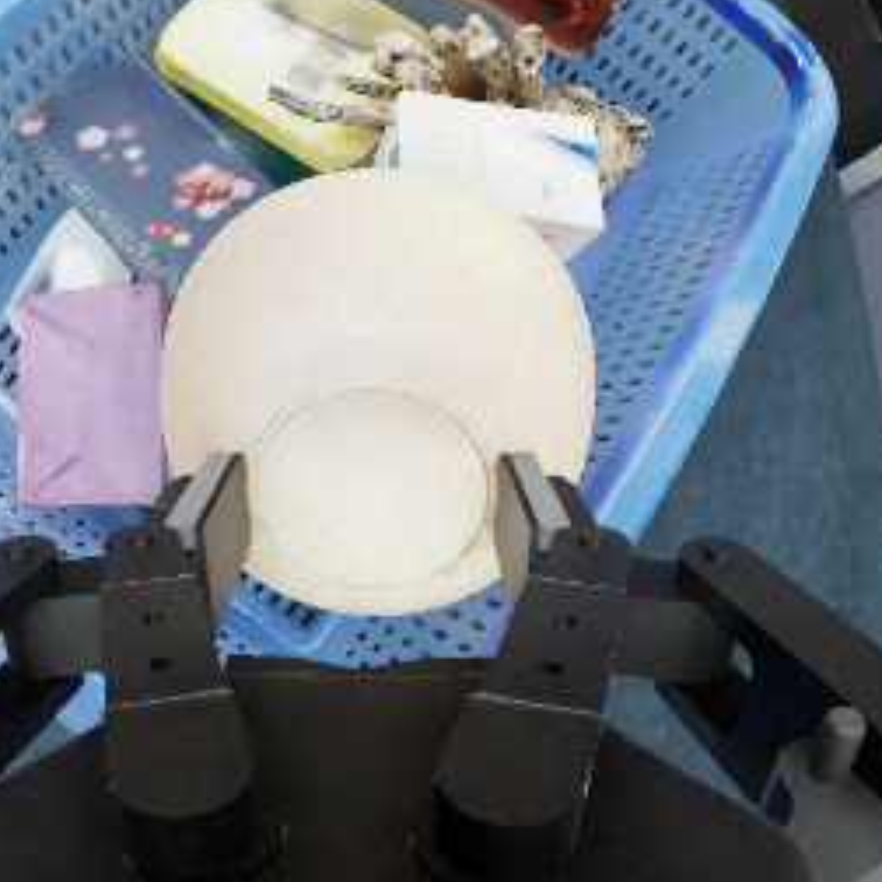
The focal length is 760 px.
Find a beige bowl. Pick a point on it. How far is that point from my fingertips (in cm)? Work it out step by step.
Where the fingertips would meet: at (371, 504), depth ≈ 15.0 cm
Beige bowl: at (358, 484), depth ≈ 15.3 cm
Ahead = object depth − fingertip depth = 15.3 − 15.0 = 0.3 cm
Right of the fingertips ≈ -0.3 cm
Down from the fingertips ≈ -0.4 cm
Distance = √(ahead² + right² + down²) = √(0.3² + (-0.3)² + (-0.4)²) = 0.6 cm
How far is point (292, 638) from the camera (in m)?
0.28
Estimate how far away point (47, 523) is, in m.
0.23
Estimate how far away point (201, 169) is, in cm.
24.9
